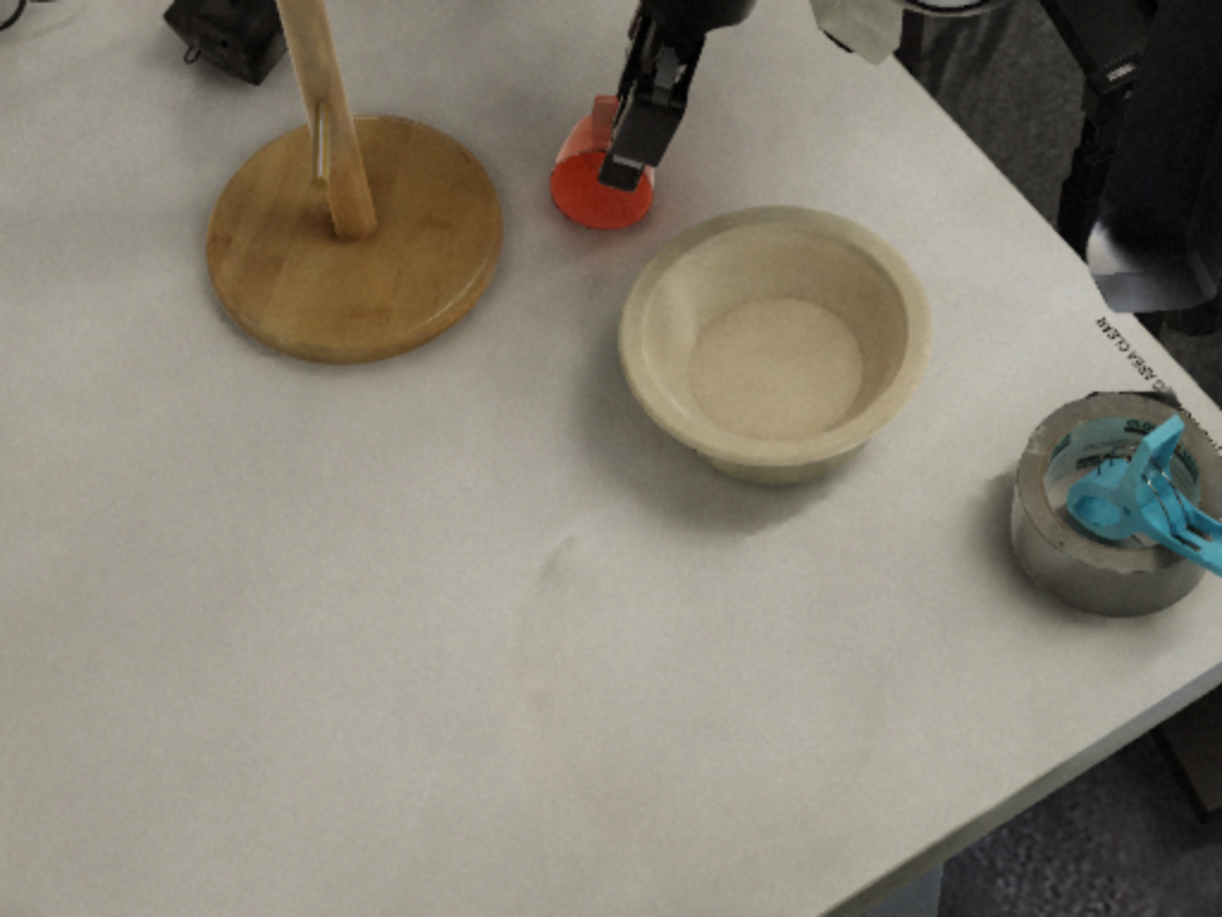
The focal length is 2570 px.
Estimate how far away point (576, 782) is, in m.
1.25
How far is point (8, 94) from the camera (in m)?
1.50
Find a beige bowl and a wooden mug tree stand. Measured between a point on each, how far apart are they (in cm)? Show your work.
Beige bowl: pixel (817, 347), depth ≈ 133.9 cm
Wooden mug tree stand: pixel (387, 268), depth ≈ 139.7 cm
Gap in the image plane ≈ 23.3 cm
Depth gap = 139.7 − 133.9 = 5.8 cm
Distance = √(gap in the image plane² + depth gap²) = √(23.3² + 5.8²) = 24.0 cm
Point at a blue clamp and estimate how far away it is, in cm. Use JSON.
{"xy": [1156, 514], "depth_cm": 123.8}
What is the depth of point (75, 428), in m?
1.37
